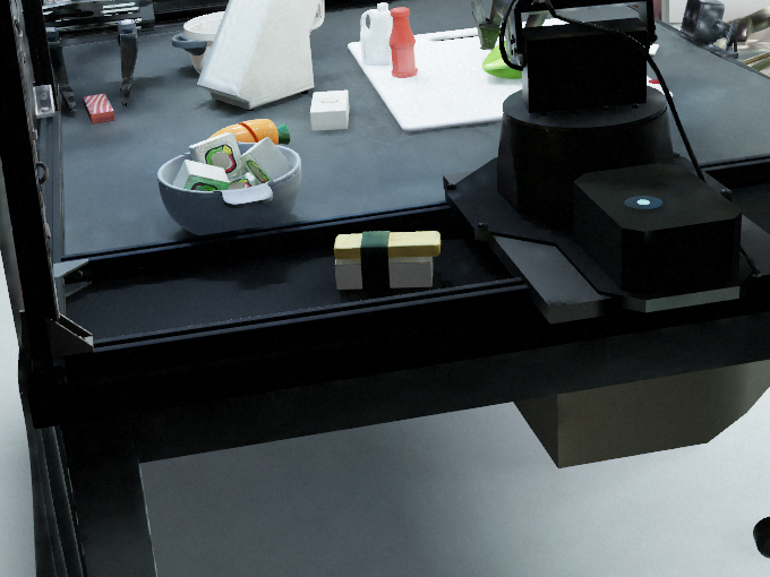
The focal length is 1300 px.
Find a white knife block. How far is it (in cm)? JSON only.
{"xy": [258, 15], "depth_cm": 138.1}
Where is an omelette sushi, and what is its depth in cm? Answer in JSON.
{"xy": [369, 278], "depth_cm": 95.7}
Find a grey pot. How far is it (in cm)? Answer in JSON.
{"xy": [203, 214], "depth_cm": 103.5}
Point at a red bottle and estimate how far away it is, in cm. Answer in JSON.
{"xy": [407, 68], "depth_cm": 143.9}
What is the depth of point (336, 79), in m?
1.49
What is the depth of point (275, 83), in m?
1.41
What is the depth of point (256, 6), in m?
1.39
